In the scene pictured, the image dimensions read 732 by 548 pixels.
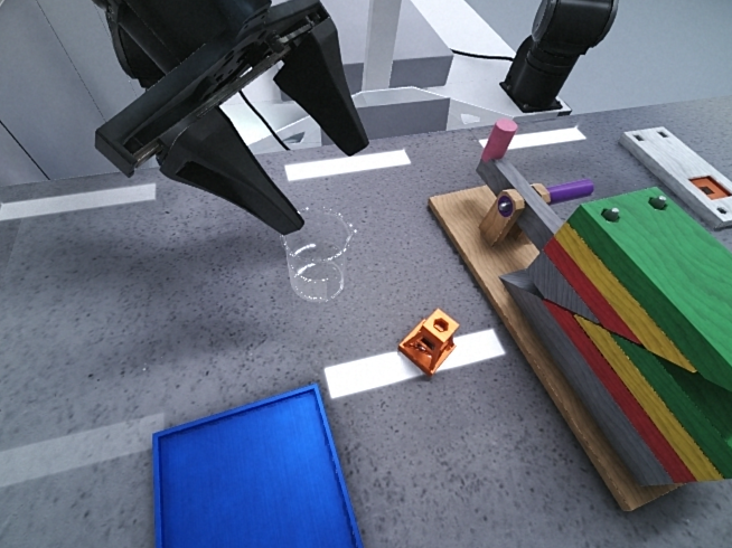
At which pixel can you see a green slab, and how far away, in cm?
(651,244), 19.4 cm

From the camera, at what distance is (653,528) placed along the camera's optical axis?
0.697ft

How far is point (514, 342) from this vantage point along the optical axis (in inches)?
10.63

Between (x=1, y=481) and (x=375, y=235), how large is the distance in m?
0.29

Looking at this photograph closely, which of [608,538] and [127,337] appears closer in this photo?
[608,538]

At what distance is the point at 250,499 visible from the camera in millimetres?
192

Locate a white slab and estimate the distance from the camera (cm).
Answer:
(660,143), 41.6 cm

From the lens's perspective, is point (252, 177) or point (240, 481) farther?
point (240, 481)

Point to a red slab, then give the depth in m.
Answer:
(672,465), 0.194 m

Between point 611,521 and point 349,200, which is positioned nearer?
point 611,521

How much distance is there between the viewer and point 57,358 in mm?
227

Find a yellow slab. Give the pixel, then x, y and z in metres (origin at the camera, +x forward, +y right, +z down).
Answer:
[665, 424], at (0.191, 0.154, 0.078)

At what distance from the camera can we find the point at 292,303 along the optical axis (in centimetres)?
26.9

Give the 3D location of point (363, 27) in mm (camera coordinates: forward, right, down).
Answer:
(634, -8, -443)

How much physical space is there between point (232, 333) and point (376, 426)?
4.75 inches

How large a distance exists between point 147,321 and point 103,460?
0.300 feet

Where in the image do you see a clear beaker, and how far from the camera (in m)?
[315, 246], 0.269 m

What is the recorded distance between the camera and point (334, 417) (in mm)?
226

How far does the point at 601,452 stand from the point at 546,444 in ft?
0.10

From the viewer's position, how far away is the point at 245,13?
0.15m

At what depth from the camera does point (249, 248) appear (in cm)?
29.4

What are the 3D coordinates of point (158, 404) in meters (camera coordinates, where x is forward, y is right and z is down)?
(0.218, -0.136, 0.085)
